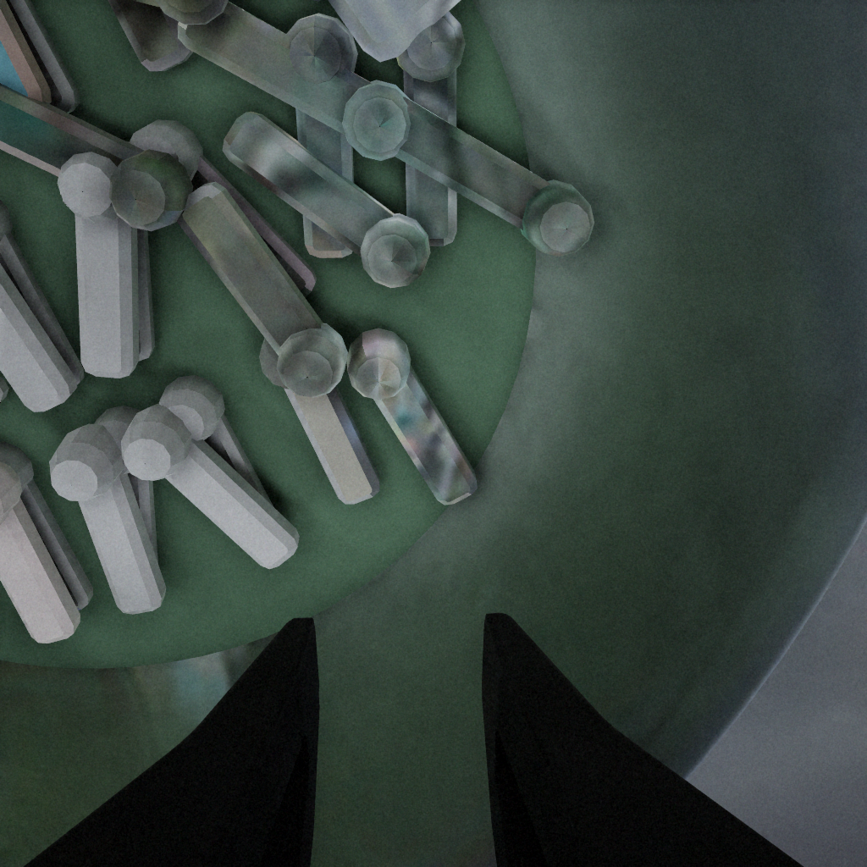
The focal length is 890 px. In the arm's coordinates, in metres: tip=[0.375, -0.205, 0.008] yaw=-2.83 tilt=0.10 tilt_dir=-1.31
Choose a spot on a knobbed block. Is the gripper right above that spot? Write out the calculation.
Knobbed block: at (312, 355)
Spot straight below the gripper: (395, 396)
Gap right in the picture ≈ -0.017 m
Gap up in the picture ≈ 0.017 m
Picture right, in the arm's axes = (cos(yaw), sin(yaw)) = (cos(-2.83), sin(-2.83)) = (-0.952, -0.307)
Picture up, in the arm's axes = (-sin(yaw), cos(yaw)) = (0.307, -0.952)
Move = gap right * picture right + gap up * picture up = -0.017 * (-0.952, -0.307) + 0.017 * (0.307, -0.952) = (0.021, -0.011) m
Goal = tip + move = (0.375, -0.205) + (0.021, -0.011) = (0.396, -0.216) m
Distance to move = sqrt(0.021^2 + (-0.011)^2) = 0.024 m
Lined up (within 0.02 m)? 0.024 >= 0.02, so no
